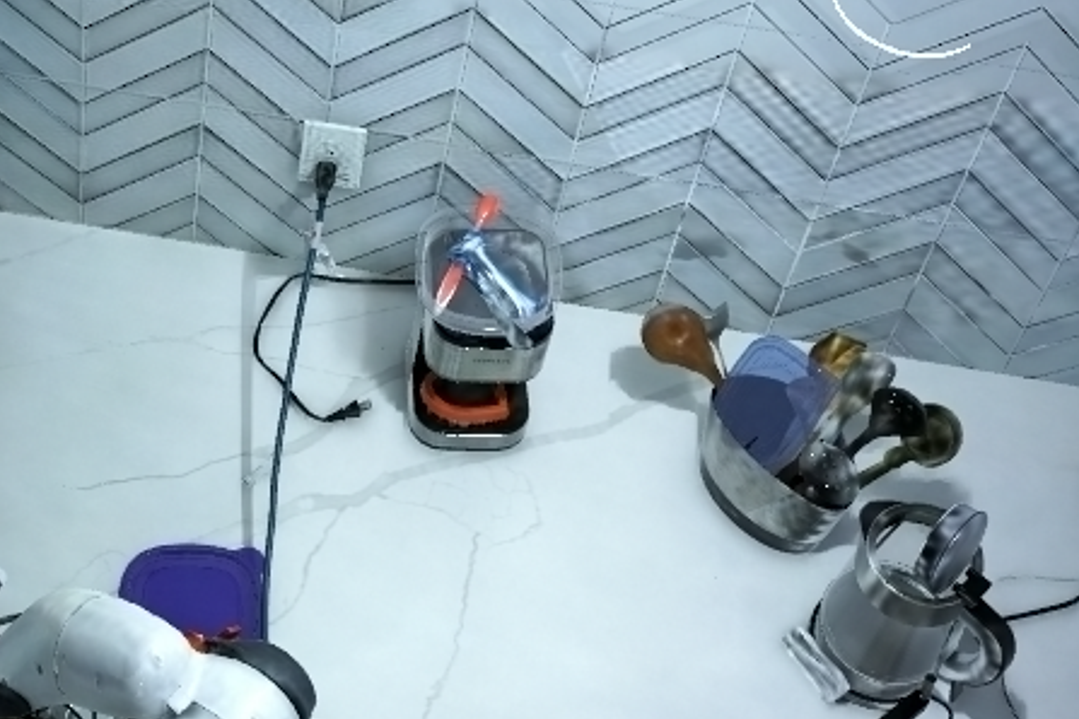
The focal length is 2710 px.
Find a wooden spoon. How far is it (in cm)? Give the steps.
Position in the image: (669, 329)
Endpoints: (642, 321), (714, 354)
Apparent size = √((714 − 642)² + (354 − 321)²) = 79 px
Physical size ≈ 9.7 cm
Distance from the camera = focal length × physical size ÷ apparent size = 2710 × 9.7 ÷ 79 = 332.7 cm
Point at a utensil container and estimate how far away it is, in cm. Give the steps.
Position in the image: (783, 507)
Endpoints: (702, 439), (827, 535)
Apparent size = √((827 − 702)² + (535 − 439)²) = 158 px
Physical size ≈ 18.5 cm
Distance from the camera = focal length × physical size ÷ apparent size = 2710 × 18.5 ÷ 158 = 317.3 cm
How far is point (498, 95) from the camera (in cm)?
317.9
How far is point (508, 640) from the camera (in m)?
3.211
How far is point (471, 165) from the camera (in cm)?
329.6
